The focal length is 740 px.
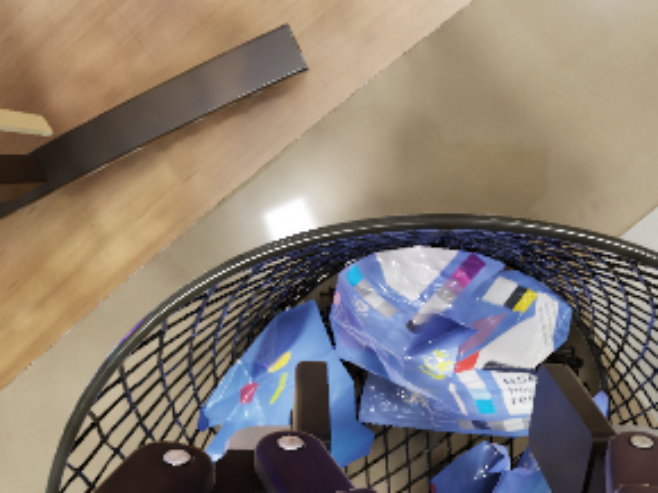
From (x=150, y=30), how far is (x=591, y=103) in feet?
3.466

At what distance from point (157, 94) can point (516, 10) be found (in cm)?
94.7

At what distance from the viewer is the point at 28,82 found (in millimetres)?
1204

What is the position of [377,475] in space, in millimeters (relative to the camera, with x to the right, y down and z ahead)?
(18, 82, 257)

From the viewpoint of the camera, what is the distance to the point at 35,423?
0.889ft

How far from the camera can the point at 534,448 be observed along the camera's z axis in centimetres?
16.4

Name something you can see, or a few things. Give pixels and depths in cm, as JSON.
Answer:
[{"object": "black mesh basket", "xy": [434, 223], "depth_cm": 13.6}, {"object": "blue wrapper", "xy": [407, 312], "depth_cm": 19.6}]

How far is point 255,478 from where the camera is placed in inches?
4.67

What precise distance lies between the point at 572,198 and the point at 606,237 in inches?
4.38

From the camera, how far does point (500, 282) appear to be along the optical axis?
0.234 metres

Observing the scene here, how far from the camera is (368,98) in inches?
9.59

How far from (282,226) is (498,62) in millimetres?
91

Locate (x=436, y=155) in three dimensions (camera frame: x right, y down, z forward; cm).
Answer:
(3.6, -3.0, 24.3)

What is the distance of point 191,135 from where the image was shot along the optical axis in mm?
1180

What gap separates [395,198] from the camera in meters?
0.246
